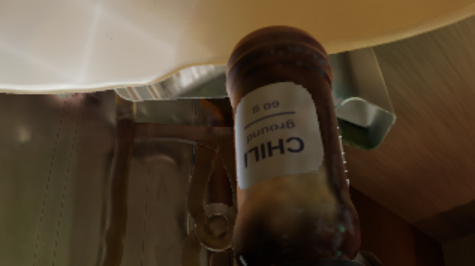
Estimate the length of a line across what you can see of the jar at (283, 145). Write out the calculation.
Physical span ≈ 3.9 cm
Edge pixels: (235, 151), (341, 140)
Apparent span = √((341 − 235)² + (151 − 140)²) = 107 px
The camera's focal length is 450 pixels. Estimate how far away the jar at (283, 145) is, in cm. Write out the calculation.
Distance from the camera = focal length × physical span ÷ apparent span = 450 × 3.9 ÷ 107 = 16.4 cm
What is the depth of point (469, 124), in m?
1.575
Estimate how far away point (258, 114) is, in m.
0.159
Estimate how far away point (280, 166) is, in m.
0.146
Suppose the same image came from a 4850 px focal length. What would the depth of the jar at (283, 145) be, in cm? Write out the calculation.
Distance from the camera = focal length × physical span ÷ apparent span = 4850 × 3.9 ÷ 107 = 176.8 cm
